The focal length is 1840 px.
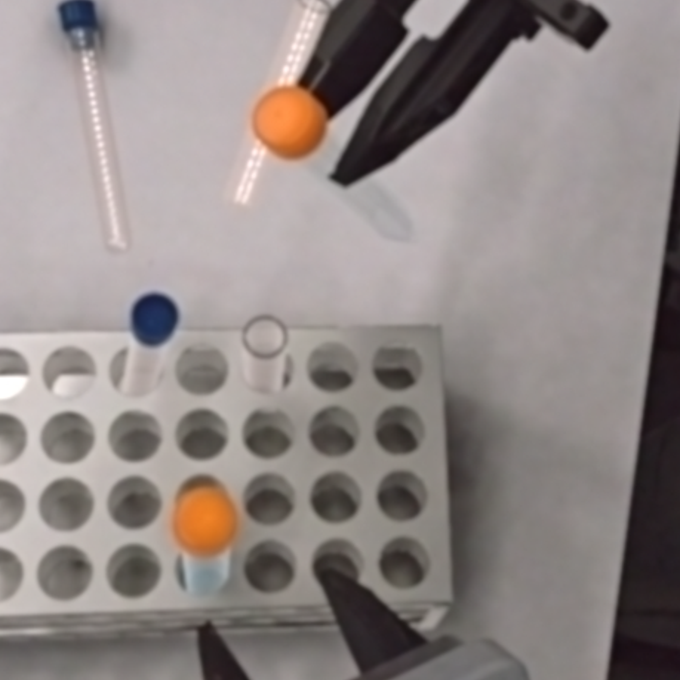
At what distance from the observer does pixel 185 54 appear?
775 mm

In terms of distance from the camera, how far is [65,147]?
76.2 centimetres

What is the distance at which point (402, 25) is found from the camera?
22.77 inches

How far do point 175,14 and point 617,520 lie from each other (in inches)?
11.05

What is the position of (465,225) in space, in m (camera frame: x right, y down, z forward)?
(0.052, -0.047, 0.759)

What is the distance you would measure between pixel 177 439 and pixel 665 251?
0.592 meters

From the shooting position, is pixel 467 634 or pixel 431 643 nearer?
pixel 431 643

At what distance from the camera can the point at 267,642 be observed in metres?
0.712

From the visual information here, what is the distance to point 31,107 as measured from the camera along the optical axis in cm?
76.5

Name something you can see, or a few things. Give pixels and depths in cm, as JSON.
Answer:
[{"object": "blue capped clear tube", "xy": [113, 228], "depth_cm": 74.0}, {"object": "open clear tube", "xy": [260, 377], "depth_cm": 64.9}]

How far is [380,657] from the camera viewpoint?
1.711ft

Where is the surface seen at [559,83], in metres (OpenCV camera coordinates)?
(0.093, -0.109, 0.777)

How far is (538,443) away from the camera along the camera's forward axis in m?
0.736

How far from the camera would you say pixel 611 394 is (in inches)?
29.19

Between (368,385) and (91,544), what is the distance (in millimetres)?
111

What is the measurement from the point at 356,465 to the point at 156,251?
149mm
